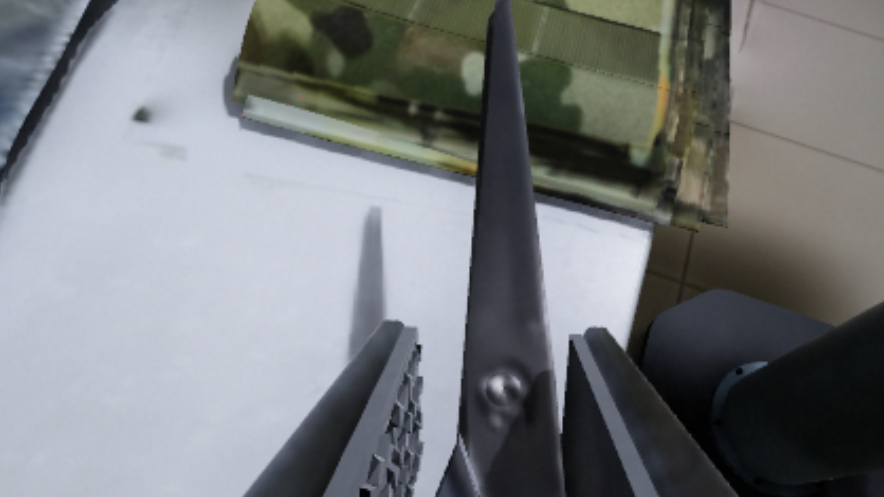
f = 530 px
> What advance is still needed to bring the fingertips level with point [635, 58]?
Around 10.0 cm.
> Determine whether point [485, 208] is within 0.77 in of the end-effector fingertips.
No.
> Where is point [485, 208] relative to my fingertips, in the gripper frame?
Left by 0.1 cm, up by 2.9 cm, forward by 2.0 cm.
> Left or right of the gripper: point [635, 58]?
Right.
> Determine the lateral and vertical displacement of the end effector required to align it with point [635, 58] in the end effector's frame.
Right by 4.4 cm, up by 6.6 cm.
